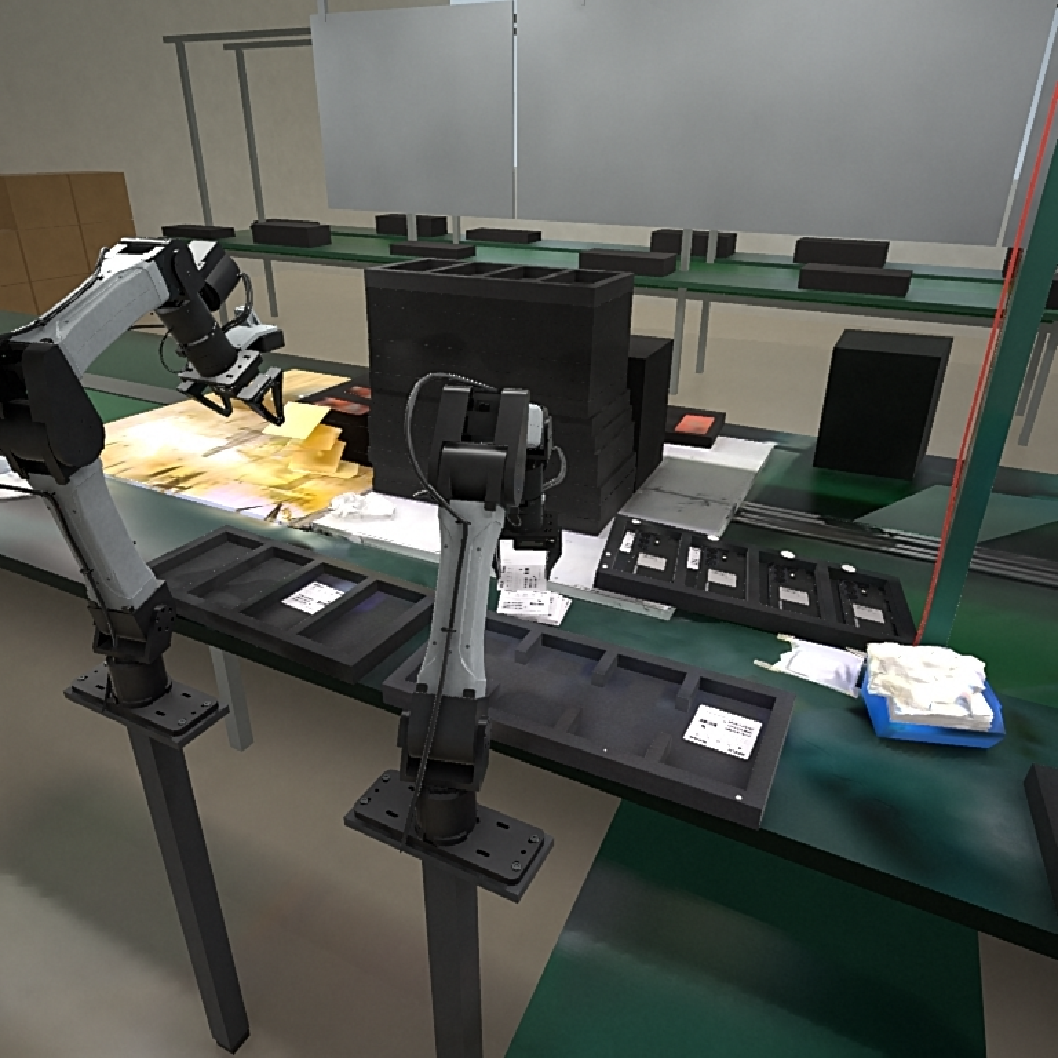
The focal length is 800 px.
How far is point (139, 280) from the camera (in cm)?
88.5
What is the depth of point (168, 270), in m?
0.921
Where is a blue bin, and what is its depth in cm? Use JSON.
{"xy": [987, 740], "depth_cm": 94.9}
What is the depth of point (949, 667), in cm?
101.6
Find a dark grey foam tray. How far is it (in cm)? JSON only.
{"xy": [642, 695], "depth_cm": 104.9}
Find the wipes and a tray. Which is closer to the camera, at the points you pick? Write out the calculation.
Wipes: at (944, 681), depth ≈ 98.9 cm
Tray: at (790, 623), depth ≈ 118.7 cm
Comparison: 98.9 < 118.7
Closer to the camera: wipes
